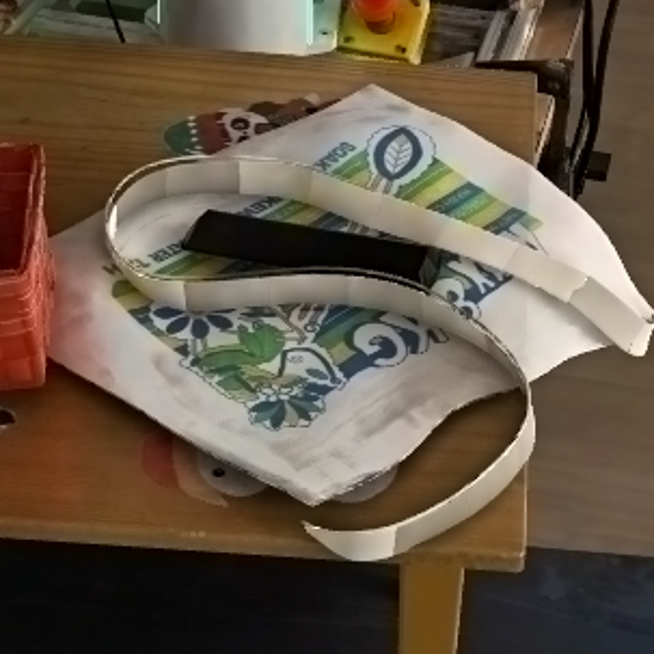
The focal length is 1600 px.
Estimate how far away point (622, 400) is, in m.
2.394
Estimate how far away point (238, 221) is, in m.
0.974
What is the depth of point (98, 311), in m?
0.908
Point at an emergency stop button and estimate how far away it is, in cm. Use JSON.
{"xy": [378, 31], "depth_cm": 155.8}
